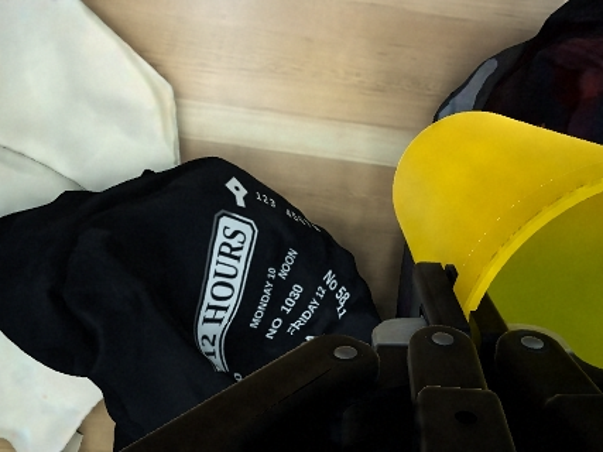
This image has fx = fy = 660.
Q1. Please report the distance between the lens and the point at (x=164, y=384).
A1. 14.0 inches

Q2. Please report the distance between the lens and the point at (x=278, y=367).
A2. 4.3 inches

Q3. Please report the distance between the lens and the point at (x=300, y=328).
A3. 16.3 inches

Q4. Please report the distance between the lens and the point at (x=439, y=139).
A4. 9.0 inches

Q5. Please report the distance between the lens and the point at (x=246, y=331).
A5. 16.1 inches

